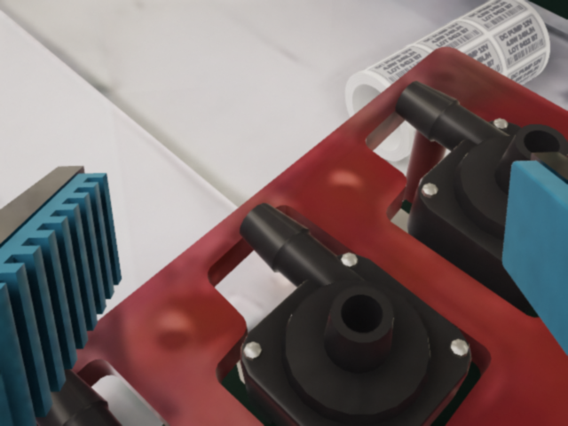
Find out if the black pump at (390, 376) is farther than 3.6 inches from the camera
Yes

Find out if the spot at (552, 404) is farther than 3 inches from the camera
Yes

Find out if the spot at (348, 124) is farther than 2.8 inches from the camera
Yes

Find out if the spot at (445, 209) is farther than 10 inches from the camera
No

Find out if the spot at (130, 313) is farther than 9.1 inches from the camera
No

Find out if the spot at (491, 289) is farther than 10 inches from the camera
No

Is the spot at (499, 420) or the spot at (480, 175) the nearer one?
The spot at (499, 420)

